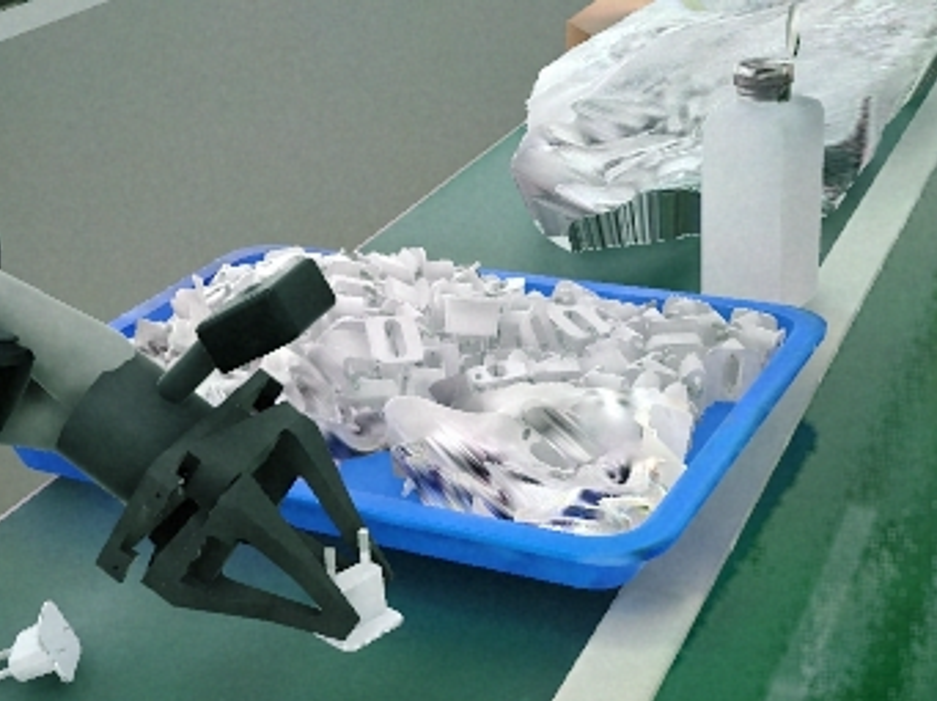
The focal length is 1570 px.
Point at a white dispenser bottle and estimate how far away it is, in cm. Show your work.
Pixel: (784, 204)
Edges: (700, 196), (820, 201)
Size in the image = sqrt((820 - 700)**2 + (201 - 196)**2) = 120 px
Physical size ~ 8.3 cm
Distance from the camera = focal length * physical size / size in the image = 1570 * 8.3 / 120 = 108.6 cm
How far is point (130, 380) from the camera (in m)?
0.65
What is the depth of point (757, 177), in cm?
102.9
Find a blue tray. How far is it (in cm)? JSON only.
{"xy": [669, 518], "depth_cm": 76.9}
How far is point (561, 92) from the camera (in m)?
1.50
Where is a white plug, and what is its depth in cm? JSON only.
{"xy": [353, 586], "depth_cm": 65.4}
